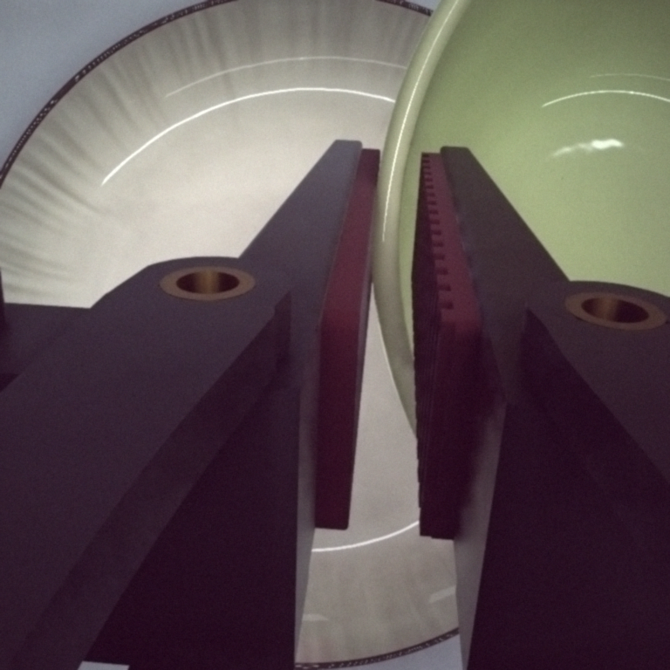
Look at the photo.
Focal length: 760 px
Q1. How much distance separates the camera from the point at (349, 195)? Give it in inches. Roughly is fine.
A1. The depth is 4 inches.

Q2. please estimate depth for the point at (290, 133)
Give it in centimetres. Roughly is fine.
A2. That's 22 centimetres.

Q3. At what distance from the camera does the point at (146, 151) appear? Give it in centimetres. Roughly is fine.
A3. 21 centimetres, roughly.

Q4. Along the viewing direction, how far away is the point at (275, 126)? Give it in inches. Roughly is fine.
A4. The point at (275, 126) sits about 9 inches away.

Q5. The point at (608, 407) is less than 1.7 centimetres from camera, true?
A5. nope

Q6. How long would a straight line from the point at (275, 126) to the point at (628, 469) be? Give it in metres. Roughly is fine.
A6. Straight line: 0.20 metres.

